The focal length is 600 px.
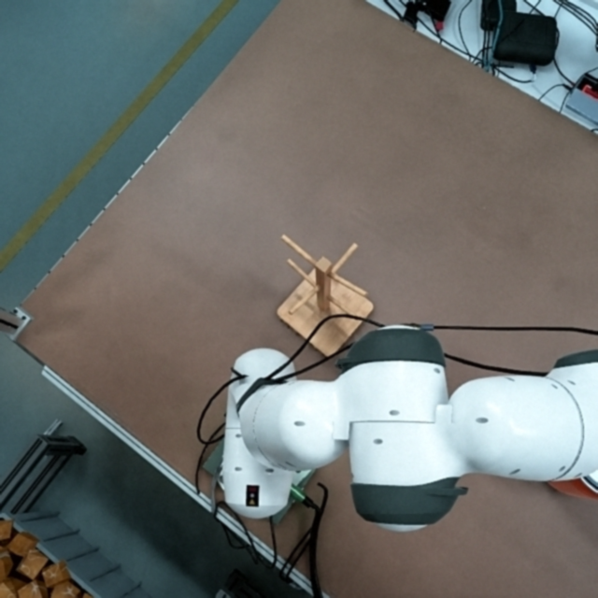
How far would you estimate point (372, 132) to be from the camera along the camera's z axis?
1.446 m

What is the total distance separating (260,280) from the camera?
1363mm

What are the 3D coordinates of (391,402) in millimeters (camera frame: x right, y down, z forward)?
(95, 107, 617)

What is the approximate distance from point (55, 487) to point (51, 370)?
0.860m

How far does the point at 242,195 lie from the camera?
4.660 feet

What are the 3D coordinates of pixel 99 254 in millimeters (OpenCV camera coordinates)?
(-468, -104, 1400)

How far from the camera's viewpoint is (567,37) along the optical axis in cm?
149.3

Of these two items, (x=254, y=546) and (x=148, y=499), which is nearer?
(x=254, y=546)

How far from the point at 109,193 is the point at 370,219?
1.277m

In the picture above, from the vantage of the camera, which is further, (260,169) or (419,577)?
(260,169)

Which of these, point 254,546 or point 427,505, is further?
point 254,546

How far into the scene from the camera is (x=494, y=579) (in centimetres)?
117.9

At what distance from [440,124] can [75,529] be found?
65.13 inches

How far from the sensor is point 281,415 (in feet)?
2.172

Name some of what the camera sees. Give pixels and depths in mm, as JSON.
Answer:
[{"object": "black pouch", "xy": [525, 43], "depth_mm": 1433}, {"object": "silver-grey box", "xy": [576, 103], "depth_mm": 1425}, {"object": "wooden mug tree", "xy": [307, 297], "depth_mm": 1098}]

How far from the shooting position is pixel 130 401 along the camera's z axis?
4.289 ft

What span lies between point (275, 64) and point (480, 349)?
865mm

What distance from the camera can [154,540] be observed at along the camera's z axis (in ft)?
6.396
